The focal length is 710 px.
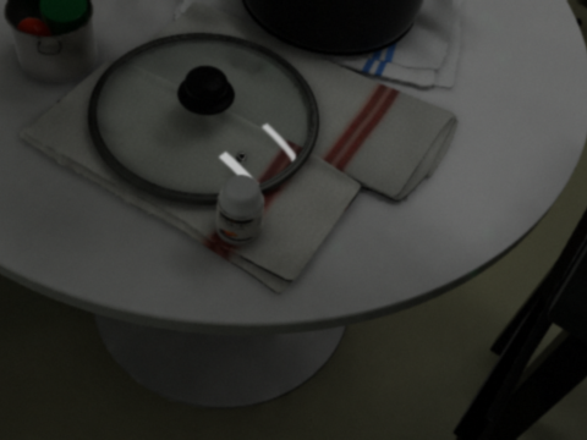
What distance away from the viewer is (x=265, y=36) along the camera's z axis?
2.841 feet

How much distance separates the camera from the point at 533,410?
0.786 metres

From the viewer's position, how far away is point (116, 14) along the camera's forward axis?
871 mm

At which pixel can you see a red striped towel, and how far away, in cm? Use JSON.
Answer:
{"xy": [319, 204], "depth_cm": 73.1}

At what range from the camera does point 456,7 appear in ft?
3.115

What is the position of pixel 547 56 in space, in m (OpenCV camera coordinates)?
(0.330, -0.212, 0.918)

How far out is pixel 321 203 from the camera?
28.80 inches

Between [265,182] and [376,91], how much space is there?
0.199m

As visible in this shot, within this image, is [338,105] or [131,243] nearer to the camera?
[131,243]

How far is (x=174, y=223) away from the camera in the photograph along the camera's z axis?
702 mm

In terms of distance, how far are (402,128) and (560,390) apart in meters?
0.327

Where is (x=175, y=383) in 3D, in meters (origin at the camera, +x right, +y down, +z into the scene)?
(-0.224, 0.311, 1.362)

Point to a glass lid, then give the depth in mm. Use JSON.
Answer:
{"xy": [204, 127], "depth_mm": 739}

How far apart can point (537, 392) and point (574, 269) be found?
320mm

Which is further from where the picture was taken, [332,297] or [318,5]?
[318,5]

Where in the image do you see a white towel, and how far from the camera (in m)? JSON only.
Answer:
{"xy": [440, 26], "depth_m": 0.916}

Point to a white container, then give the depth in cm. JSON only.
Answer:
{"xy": [237, 232], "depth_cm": 67.2}

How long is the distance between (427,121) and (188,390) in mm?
781

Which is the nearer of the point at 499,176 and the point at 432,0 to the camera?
the point at 499,176

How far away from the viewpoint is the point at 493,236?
741 millimetres

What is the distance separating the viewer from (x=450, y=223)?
0.745m
